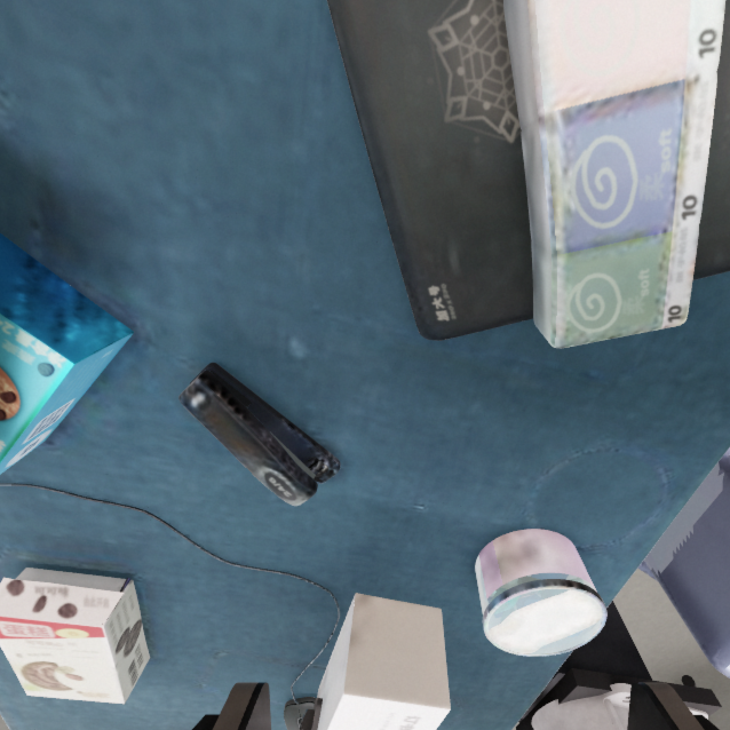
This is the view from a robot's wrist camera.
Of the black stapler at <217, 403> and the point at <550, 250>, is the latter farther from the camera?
No.

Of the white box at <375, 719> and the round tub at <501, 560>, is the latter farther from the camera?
Yes.

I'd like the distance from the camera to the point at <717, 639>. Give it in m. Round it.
0.38 m.

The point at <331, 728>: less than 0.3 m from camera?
Yes.

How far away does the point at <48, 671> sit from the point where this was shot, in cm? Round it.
40 cm.

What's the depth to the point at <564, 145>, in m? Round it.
0.16 m.

